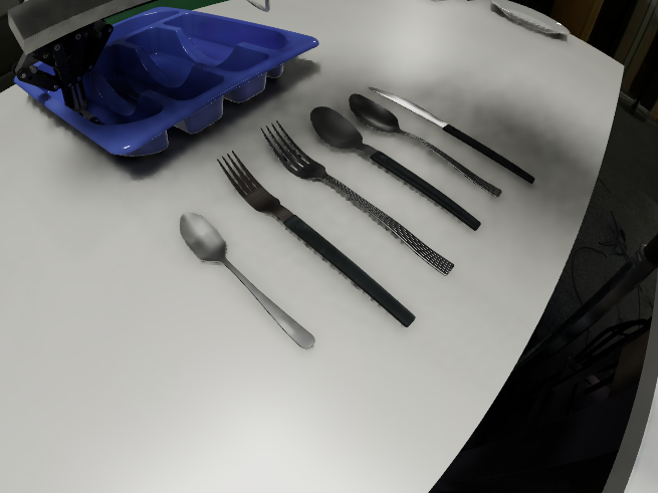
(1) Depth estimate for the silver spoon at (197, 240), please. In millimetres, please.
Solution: 248
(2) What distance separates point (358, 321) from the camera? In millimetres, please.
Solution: 226
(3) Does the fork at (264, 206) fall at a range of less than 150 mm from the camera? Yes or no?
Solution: No.
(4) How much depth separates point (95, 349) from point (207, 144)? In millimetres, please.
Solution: 126
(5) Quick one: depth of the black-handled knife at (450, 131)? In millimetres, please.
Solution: 361
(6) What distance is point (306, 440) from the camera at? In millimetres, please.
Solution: 179
